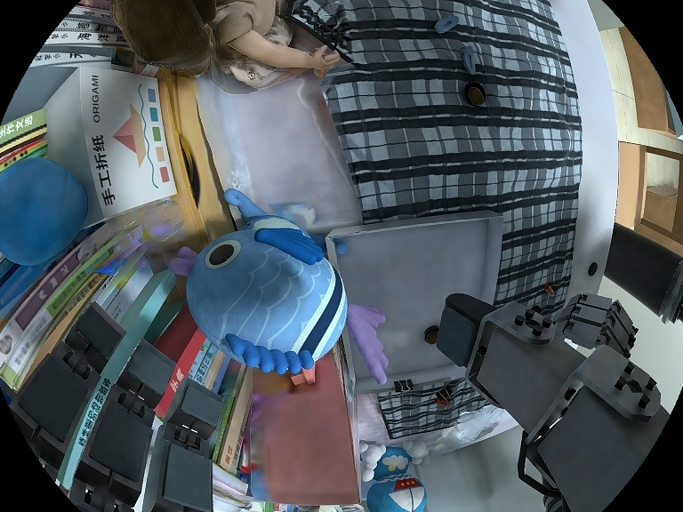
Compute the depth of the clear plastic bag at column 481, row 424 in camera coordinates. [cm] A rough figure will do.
I'd say 50 cm.
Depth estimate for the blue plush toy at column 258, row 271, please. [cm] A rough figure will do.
Looks like 16 cm.
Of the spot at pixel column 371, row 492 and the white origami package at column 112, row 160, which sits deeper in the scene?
Farther: the spot at pixel column 371, row 492
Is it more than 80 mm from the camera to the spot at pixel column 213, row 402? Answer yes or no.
yes
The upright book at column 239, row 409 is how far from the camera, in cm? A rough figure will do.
Somewhere near 28 cm.
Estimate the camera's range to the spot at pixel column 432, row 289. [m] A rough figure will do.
The spot at pixel column 432, row 289 sits about 0.35 m away.
